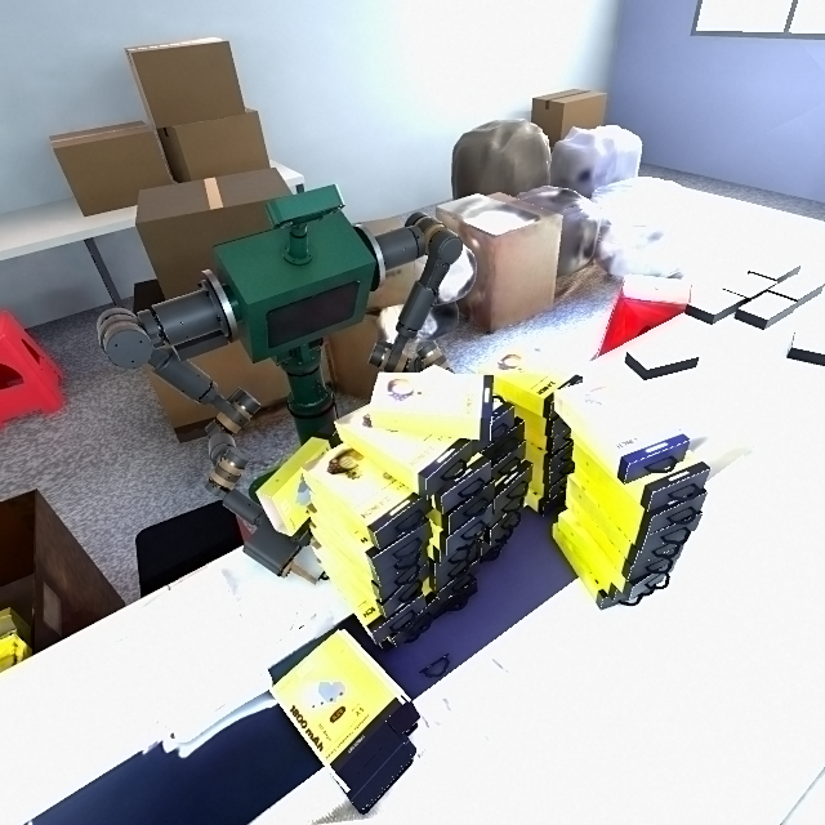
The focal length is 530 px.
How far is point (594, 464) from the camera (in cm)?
86.8
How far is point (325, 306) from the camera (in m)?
1.26
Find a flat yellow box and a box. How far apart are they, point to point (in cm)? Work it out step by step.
Flat yellow box: pixel (330, 716), depth ~ 87.3 cm
Box: pixel (450, 524), depth ~ 80.5 cm
Gap in the image plane ~ 38.3 cm
Depth gap = 87.3 - 80.5 = 6.8 cm
Distance = sqrt(gap in the image plane**2 + depth gap**2) = sqrt(38.3**2 + 6.8**2) = 38.9 cm
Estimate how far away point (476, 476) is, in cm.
81.0
